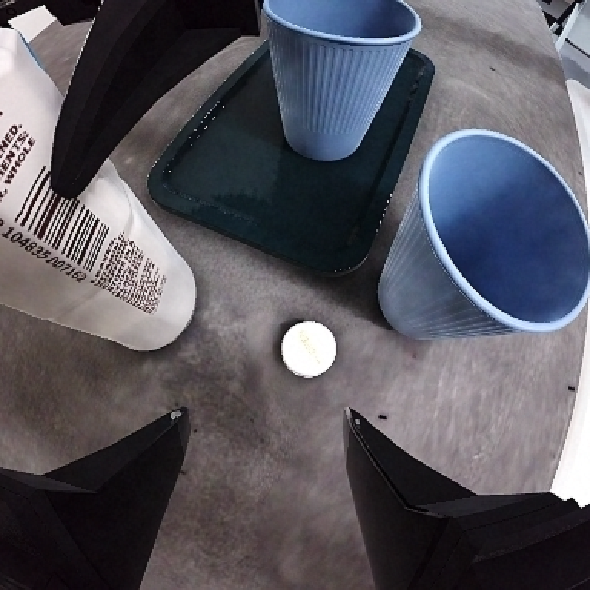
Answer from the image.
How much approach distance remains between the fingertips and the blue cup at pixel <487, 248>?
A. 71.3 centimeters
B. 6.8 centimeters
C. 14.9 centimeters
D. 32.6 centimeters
B. 6.8 centimeters
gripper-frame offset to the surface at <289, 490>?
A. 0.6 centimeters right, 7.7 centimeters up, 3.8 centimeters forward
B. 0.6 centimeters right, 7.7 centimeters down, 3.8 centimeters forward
B. 0.6 centimeters right, 7.7 centimeters down, 3.8 centimeters forward
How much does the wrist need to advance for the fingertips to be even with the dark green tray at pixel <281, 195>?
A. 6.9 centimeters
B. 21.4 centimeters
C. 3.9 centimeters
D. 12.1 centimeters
D. 12.1 centimeters
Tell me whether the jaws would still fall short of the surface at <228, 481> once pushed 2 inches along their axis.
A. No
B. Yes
A. No
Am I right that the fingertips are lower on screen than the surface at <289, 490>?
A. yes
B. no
B. no
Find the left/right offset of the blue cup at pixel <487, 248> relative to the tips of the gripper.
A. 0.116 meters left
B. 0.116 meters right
B. 0.116 meters right
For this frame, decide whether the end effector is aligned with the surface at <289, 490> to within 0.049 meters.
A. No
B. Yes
A. No
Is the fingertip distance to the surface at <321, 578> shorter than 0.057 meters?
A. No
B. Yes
A. No
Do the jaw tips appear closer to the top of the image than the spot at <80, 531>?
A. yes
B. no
A. yes
